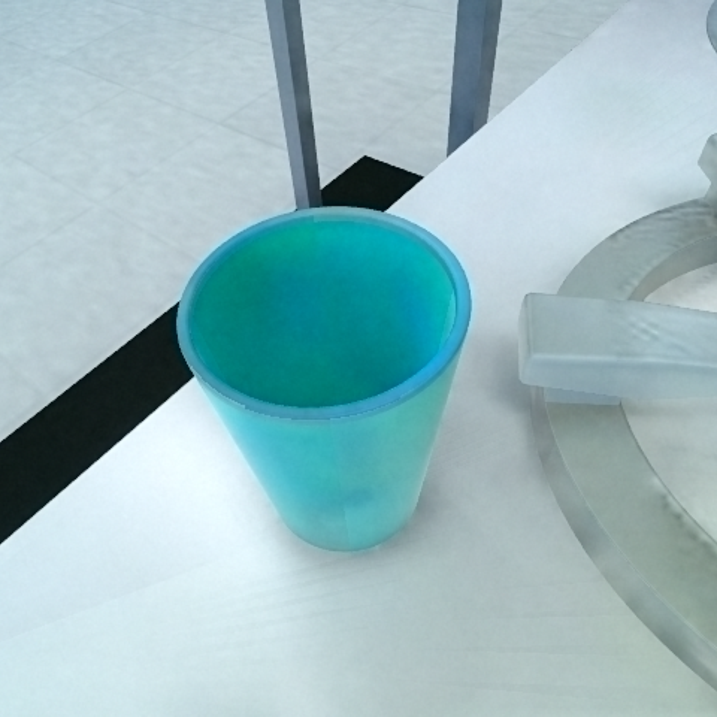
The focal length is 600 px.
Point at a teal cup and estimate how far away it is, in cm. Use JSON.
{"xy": [348, 374], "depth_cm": 11.9}
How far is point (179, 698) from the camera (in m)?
0.10
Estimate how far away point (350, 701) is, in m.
0.10
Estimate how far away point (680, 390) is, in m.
0.11
